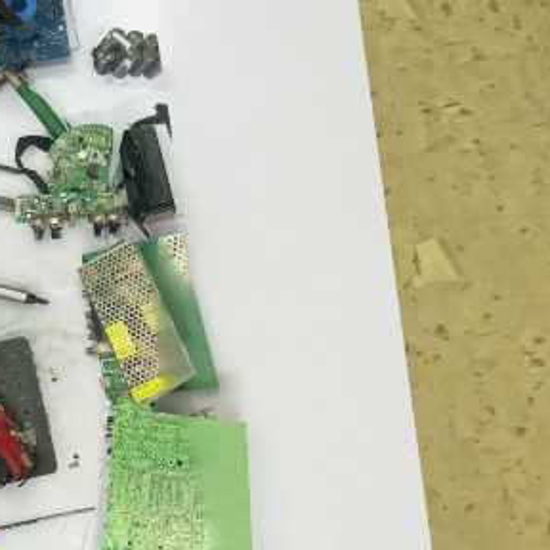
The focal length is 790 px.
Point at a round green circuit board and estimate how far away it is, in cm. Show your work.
Position in the image: (84, 161)
Endpoints: (79, 126), (79, 190)
Size in pixels = 190 - 126 = 64 px
Physical size: about 8.1 cm
Distance from the camera = focal length * physical size / size in pixels = 790 * 8.1 / 64 = 100.0 cm
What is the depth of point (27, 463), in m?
0.93
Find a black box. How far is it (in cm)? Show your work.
Position in the image: (142, 190)
Endpoints: (130, 129), (153, 221)
Size in pixels = sqrt((153 - 130)^2 + (221 - 129)^2) = 95 px
Physical size: about 12.2 cm
Distance from the camera = focal length * physical size / size in pixels = 790 * 12.2 / 95 = 101.5 cm
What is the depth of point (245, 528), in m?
0.89
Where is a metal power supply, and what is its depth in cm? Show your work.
Position in the image: (134, 306)
Endpoints: (102, 252), (167, 393)
Size in pixels = sqrt((167 - 102)^2 + (393 - 252)^2) = 155 px
Physical size: about 18.2 cm
Distance from the camera = focal length * physical size / size in pixels = 790 * 18.2 / 155 = 92.8 cm
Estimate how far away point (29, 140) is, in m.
1.03
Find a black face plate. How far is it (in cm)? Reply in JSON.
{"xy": [0, 375], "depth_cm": 97.8}
